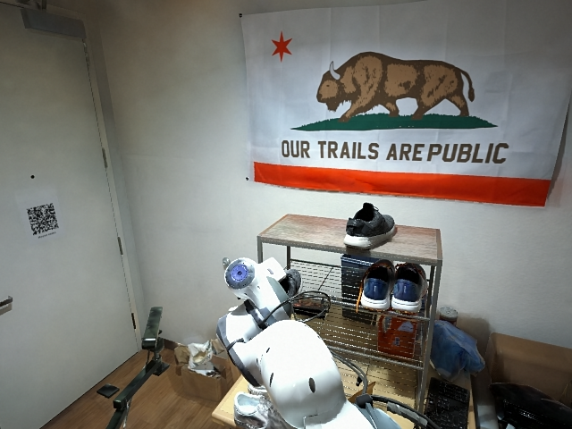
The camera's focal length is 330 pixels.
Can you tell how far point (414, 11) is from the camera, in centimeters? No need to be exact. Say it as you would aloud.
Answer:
one hundred forty centimetres
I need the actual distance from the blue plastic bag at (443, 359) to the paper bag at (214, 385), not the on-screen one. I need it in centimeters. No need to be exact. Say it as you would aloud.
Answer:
one hundred forty-six centimetres
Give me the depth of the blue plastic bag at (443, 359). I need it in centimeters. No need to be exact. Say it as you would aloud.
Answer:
one hundred thirty-nine centimetres
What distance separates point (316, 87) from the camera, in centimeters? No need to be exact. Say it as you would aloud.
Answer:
one hundred sixty-two centimetres
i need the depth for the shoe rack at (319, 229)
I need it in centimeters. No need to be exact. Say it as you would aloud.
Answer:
one hundred twenty-eight centimetres
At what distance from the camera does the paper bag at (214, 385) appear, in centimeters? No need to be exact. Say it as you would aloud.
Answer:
two hundred eighteen centimetres
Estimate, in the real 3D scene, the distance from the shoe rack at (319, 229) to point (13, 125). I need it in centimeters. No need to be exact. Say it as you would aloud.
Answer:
one hundred seventy-two centimetres
